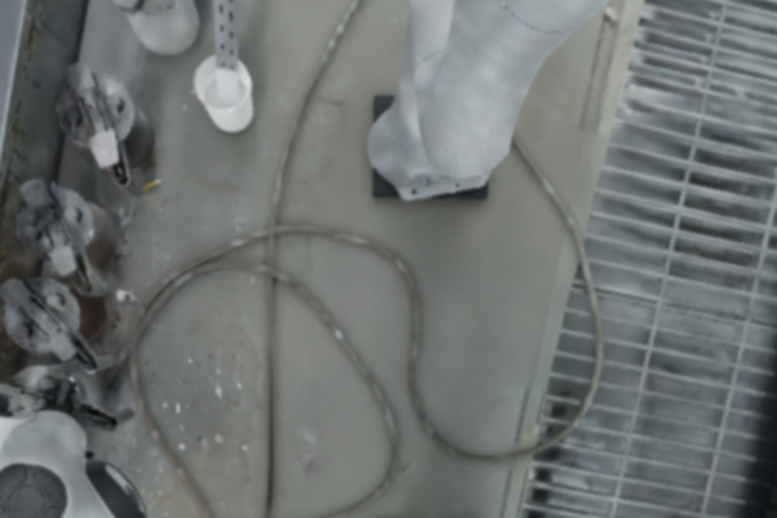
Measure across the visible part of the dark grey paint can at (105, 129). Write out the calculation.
True size ≈ 10.1 cm
Edges: (87, 149), (133, 101)
Size in the image = sqrt((133 - 87)^2 + (149 - 101)^2) = 66 px
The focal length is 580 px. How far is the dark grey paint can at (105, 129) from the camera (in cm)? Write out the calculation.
Distance = focal length * true size / size in the image = 580 * 10.1 / 66 = 88.8 cm
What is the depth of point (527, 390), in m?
1.070
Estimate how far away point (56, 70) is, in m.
0.939
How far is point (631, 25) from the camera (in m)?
1.040
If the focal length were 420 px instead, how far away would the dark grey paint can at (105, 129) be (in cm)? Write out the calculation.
Distance = focal length * true size / size in the image = 420 * 10.1 / 66 = 64.3 cm
